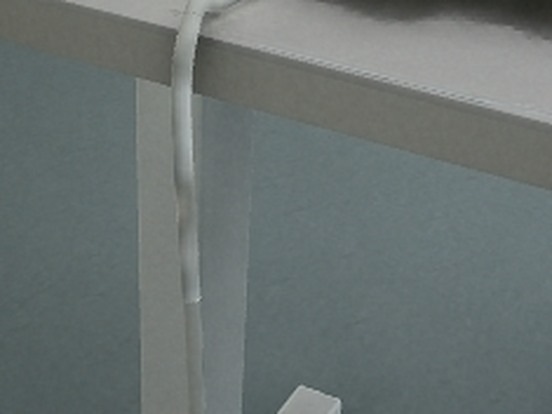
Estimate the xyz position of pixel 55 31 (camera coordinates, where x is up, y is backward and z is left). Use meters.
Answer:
(0.069, -0.370, 0.086)

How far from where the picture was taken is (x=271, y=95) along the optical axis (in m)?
0.333

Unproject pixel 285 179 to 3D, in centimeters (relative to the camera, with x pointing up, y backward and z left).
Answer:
(5.3, -177.5, -2.0)

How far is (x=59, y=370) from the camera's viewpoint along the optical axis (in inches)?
50.87

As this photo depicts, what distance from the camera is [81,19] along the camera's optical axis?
36.1 cm

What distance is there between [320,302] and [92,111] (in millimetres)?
800

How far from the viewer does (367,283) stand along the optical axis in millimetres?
1487

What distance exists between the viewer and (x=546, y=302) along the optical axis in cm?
145.7

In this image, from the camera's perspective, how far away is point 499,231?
164.0 cm

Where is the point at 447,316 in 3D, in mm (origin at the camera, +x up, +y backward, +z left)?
(-170, -1417, -266)

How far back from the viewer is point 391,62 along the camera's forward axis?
32.4cm

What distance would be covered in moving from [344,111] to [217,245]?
0.451 meters

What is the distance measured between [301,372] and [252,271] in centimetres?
25.4

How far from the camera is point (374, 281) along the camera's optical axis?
149.3 centimetres

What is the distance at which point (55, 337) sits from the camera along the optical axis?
1351 millimetres
